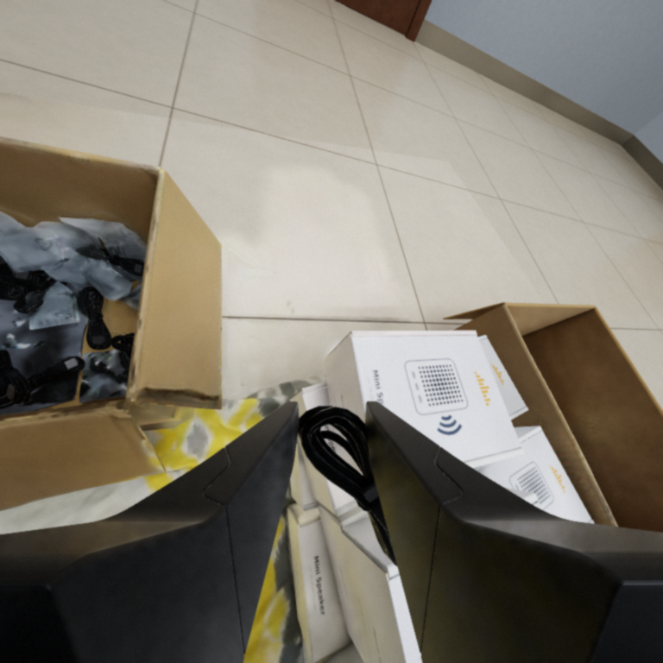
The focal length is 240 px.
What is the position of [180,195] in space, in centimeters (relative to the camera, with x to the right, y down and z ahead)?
(-21.8, -19.7, 34.6)

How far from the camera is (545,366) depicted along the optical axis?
63.7 cm

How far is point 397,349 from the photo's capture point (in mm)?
230

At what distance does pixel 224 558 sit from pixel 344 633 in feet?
1.232

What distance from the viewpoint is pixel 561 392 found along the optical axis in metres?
0.606

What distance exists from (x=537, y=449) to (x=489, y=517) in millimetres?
436

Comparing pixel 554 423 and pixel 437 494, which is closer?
pixel 437 494

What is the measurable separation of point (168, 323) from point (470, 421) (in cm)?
33.2

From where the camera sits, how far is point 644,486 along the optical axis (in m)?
0.482

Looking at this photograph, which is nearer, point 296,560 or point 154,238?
point 154,238

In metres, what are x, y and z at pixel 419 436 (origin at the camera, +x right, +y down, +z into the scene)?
(0.023, 0.027, 0.062)

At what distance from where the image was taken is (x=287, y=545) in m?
0.348

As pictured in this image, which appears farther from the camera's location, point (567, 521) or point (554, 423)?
point (554, 423)

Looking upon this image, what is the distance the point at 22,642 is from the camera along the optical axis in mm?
18

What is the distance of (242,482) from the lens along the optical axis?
0.147 ft

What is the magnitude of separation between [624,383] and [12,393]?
3.263ft

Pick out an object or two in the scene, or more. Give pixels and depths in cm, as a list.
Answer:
- white box [314,620]: 26.2 cm
- crumpled translucent bag [119,240]: 38.4 cm

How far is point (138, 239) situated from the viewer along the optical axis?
1.304ft
